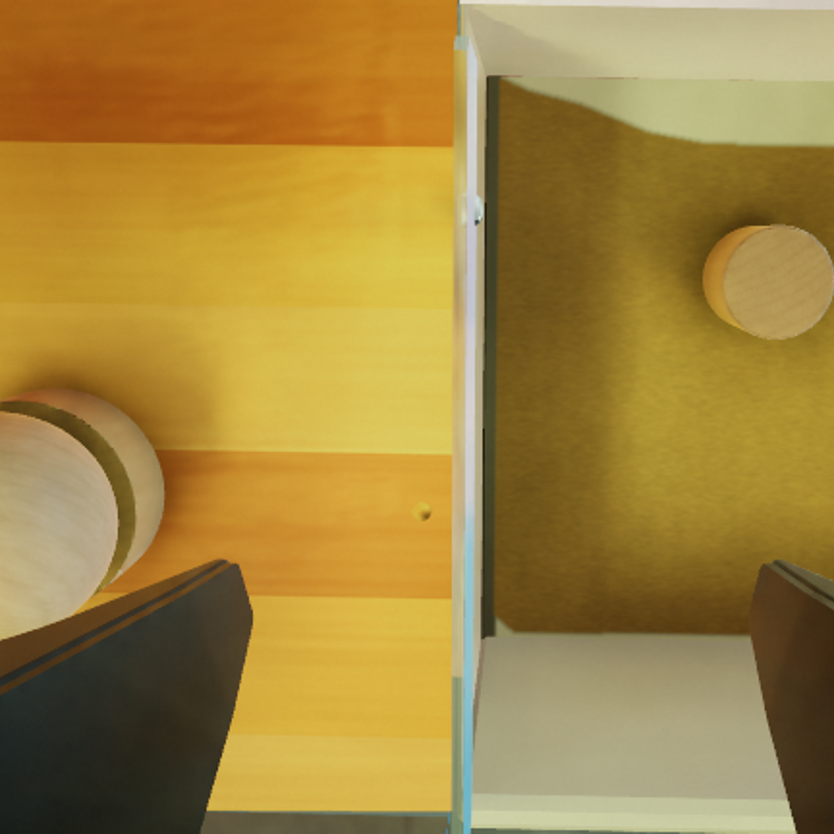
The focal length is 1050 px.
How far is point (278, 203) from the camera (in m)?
0.203
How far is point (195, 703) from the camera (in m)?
0.109
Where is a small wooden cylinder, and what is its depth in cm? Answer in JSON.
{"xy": [794, 271], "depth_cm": 26.4}
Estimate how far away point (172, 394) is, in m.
0.210
